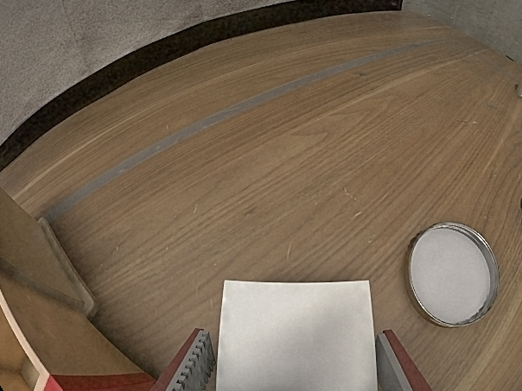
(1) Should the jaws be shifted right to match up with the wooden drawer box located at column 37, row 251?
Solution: no
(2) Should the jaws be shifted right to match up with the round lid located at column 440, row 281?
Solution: yes
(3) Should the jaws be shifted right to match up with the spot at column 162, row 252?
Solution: no
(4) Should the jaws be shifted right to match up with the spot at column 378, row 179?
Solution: yes
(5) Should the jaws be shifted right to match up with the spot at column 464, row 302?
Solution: yes
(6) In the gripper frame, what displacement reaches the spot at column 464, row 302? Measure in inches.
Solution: right: 5.1 in, then down: 1.0 in, then forward: 2.2 in
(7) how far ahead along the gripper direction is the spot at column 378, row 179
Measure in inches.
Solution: 5.5 in
